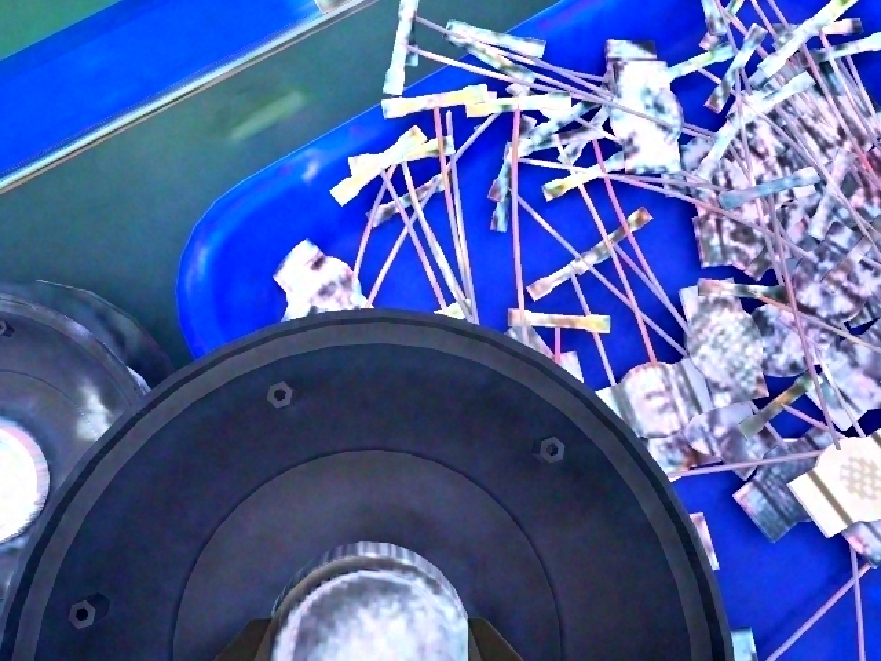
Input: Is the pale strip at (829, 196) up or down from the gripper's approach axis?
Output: Up
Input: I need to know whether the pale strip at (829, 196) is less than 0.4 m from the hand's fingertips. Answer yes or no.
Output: Yes
